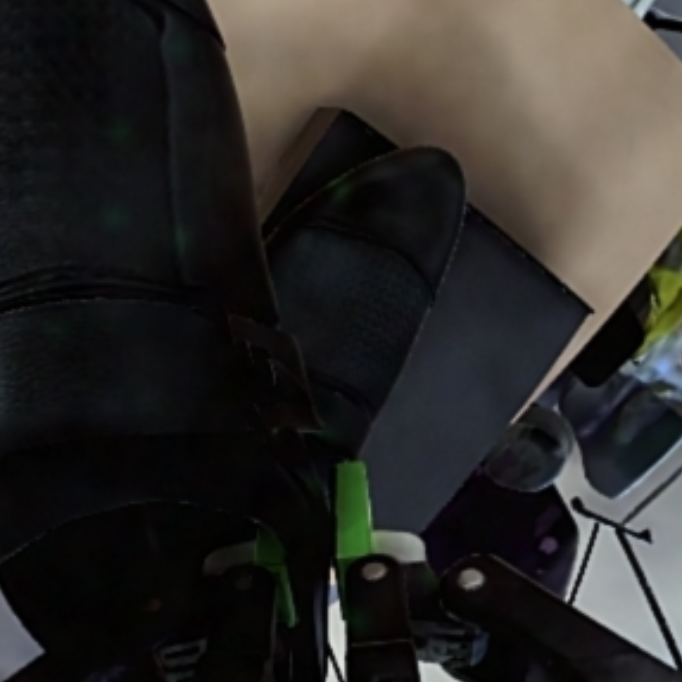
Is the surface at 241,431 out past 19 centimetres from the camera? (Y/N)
N

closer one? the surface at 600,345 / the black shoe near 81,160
The black shoe near 81,160, it seems.

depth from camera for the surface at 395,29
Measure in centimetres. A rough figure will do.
Around 32 centimetres.

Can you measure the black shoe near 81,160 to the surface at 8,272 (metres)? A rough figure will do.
About 0.03 metres, straight-line.

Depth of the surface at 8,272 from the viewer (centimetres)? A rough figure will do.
Approximately 9 centimetres.

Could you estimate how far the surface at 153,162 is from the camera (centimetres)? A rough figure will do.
11 centimetres or so.

